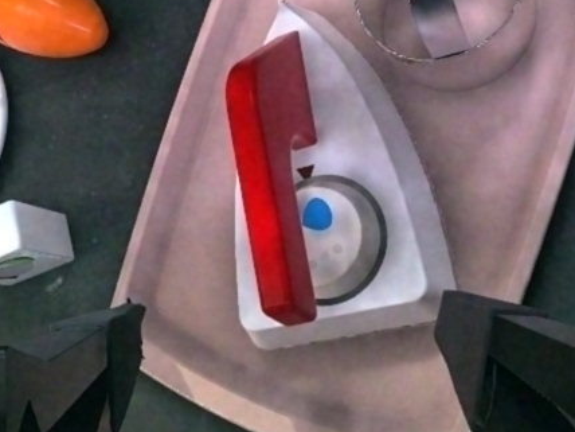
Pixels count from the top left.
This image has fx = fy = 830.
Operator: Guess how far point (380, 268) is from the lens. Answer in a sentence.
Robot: The distance from the camera to point (380, 268) comes out to 0.272 m.
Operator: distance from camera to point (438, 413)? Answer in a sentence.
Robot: Measured from the camera, point (438, 413) is 0.283 m away.
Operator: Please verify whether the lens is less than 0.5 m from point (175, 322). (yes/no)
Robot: Yes.
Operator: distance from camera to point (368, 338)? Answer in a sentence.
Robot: Seen from the camera, point (368, 338) lies at a depth of 0.297 m.
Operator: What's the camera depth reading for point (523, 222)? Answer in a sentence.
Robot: Seen from the camera, point (523, 222) lies at a depth of 0.279 m.
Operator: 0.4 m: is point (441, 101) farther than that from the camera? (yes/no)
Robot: No.
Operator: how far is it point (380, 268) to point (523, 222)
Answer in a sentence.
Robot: The actual distance between point (380, 268) and point (523, 222) is close to 0.050 m.
